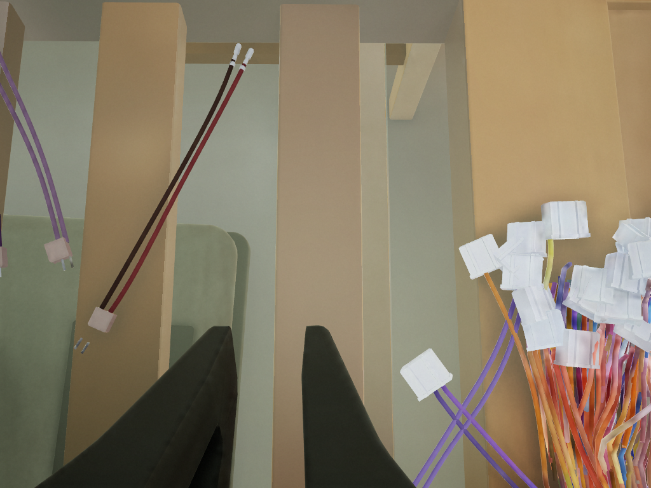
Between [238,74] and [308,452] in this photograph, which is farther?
[238,74]

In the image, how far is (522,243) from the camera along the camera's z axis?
0.15 meters

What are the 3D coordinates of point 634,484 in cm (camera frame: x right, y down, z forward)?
(7.4, 5.8, 13.7)

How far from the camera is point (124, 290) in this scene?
15.3cm

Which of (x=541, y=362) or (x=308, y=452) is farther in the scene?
(x=541, y=362)

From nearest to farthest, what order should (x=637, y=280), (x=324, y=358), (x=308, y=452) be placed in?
(x=308, y=452)
(x=324, y=358)
(x=637, y=280)

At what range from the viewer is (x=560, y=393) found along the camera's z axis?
14.1cm

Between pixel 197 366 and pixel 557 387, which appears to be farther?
pixel 557 387

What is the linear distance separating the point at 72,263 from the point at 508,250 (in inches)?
4.57

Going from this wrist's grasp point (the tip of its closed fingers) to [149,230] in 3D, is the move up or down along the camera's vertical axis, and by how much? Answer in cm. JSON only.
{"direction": "up", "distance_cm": 2.2}

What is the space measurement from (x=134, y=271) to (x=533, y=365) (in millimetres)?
107

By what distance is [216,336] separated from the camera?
8.3 cm

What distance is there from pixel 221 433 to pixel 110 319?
0.266 ft

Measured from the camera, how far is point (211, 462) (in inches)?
3.13

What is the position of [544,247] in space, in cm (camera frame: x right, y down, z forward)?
(5.7, 0.1, 14.8)

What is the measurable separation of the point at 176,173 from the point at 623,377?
0.421ft

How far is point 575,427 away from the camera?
13.9cm

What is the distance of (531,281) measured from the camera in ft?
0.48

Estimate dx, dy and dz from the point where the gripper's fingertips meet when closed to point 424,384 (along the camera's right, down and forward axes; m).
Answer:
(0.034, 0.018, 0.052)

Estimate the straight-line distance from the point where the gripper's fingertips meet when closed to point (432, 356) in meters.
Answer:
0.06

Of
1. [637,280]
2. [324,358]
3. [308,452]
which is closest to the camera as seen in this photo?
[308,452]

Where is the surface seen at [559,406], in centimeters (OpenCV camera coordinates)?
(5.9, 4.1, 14.5)

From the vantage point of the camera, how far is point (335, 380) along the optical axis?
0.226 ft

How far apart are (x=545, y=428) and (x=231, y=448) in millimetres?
90

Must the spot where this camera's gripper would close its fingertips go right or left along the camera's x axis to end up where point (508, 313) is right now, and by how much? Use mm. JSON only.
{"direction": "right", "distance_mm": 56}

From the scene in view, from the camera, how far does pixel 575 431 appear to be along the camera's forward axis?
13.9 cm
